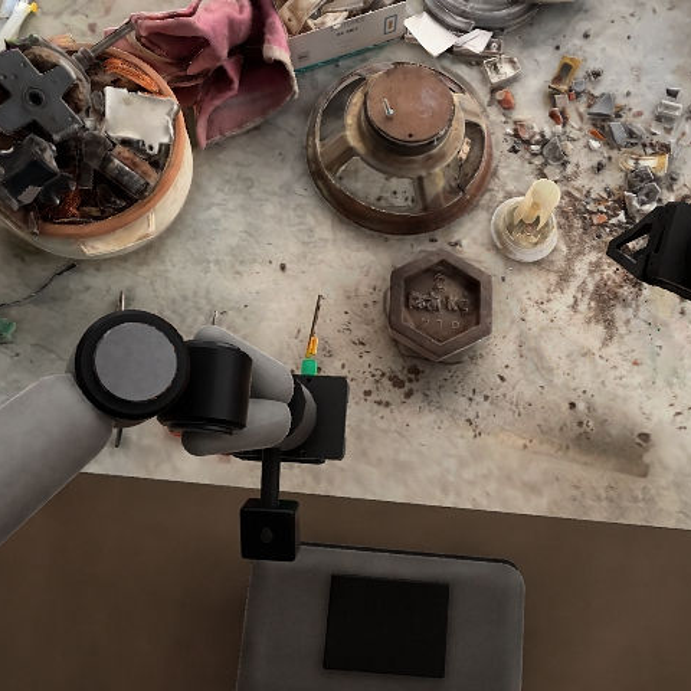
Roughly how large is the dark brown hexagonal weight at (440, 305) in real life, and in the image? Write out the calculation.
Physical span ~ 11.5 cm
Endpoints: (440, 247), (440, 359)
Span in the image = 359 - 247 = 112 px
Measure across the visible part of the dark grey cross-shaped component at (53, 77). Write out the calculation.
Physical span ~ 9.1 cm
Endpoints: (49, 41), (62, 141)
Span in the image = sqrt((62 - 49)**2 + (141 - 41)**2) = 101 px
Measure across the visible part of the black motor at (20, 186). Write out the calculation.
Physical span ~ 7.0 cm
Endpoints: (0, 207), (56, 151)
Span in the image = sqrt((56 - 0)**2 + (207 - 151)**2) = 79 px
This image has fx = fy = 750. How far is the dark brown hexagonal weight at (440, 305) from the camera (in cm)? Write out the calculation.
Distance from the camera = focal length * physical span / span in the image = 750 * 11.5 / 112 = 77.0 cm
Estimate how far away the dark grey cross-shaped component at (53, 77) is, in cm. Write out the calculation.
Distance from the camera = focal length * physical span / span in the image = 750 * 9.1 / 101 = 67.6 cm
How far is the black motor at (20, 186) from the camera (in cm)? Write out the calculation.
Distance from the camera = focal length * physical span / span in the image = 750 * 7.0 / 79 = 66.5 cm
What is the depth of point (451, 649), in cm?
124.2
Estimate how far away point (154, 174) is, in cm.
69.1
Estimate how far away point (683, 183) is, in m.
0.83
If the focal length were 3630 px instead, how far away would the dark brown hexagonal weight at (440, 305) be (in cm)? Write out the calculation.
Distance from the camera = focal length * physical span / span in the image = 3630 * 11.5 / 112 = 372.7 cm
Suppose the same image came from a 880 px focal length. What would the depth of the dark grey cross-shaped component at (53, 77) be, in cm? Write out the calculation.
Distance from the camera = focal length * physical span / span in the image = 880 * 9.1 / 101 = 79.3 cm
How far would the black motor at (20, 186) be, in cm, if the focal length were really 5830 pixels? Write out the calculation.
Distance from the camera = focal length * physical span / span in the image = 5830 * 7.0 / 79 = 516.6 cm
